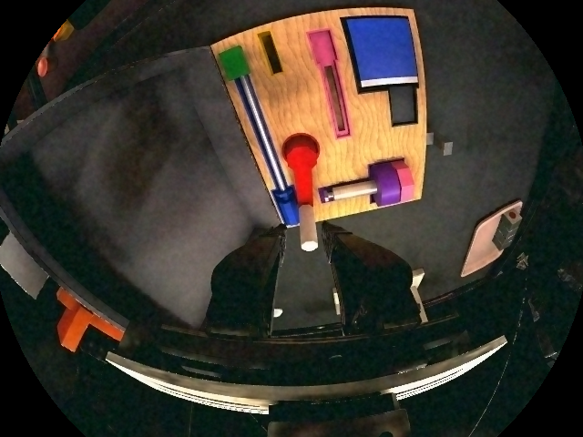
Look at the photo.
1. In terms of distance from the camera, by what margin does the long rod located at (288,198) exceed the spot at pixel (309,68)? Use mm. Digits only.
85
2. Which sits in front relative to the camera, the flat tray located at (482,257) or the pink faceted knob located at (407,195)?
pink faceted knob
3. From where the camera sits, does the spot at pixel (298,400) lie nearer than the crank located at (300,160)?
Yes
